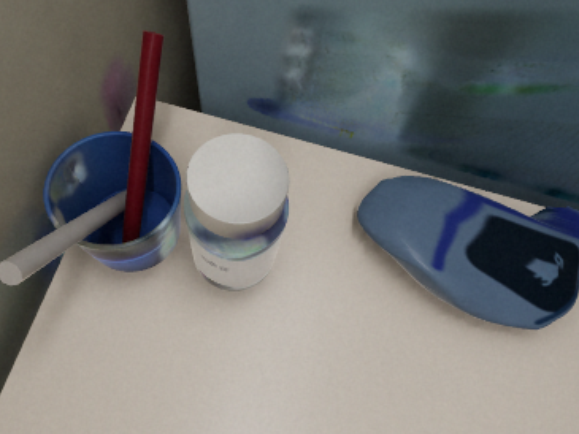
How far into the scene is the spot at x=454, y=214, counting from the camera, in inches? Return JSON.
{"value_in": 9.8}
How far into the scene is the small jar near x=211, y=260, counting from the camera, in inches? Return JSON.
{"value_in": 7.9}
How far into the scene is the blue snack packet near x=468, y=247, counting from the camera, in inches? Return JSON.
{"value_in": 9.5}
